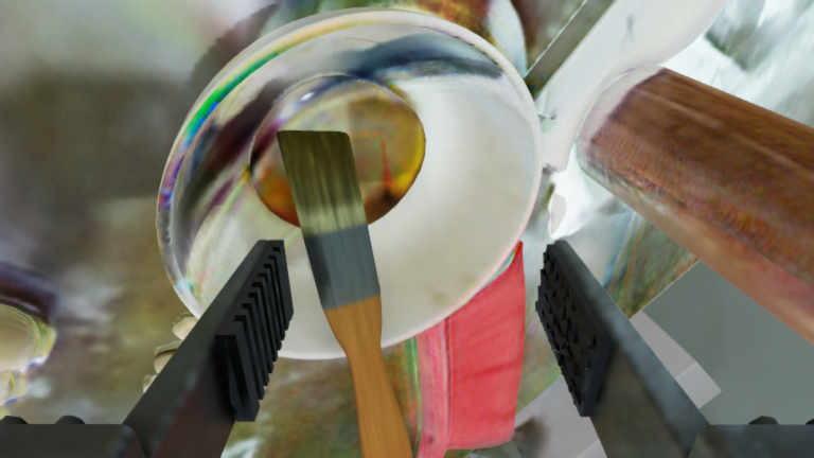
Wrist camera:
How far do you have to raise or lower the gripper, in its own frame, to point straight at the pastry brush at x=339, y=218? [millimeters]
19 down
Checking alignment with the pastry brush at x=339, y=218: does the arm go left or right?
left
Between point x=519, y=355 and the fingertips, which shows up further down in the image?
Point x=519, y=355.
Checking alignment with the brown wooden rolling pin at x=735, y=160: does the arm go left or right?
right
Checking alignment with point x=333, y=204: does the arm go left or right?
left
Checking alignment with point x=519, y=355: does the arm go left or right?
right
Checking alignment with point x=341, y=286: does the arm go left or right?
left
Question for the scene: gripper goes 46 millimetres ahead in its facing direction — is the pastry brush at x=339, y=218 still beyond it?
Yes.
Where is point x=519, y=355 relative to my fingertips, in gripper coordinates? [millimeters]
86 right, 177 down, 160 forward
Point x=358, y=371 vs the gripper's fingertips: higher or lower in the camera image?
Lower.
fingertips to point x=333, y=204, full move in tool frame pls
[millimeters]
34 left, 13 down, 79 forward
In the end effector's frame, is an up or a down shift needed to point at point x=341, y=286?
down
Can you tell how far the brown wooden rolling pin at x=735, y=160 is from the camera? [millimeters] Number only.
212
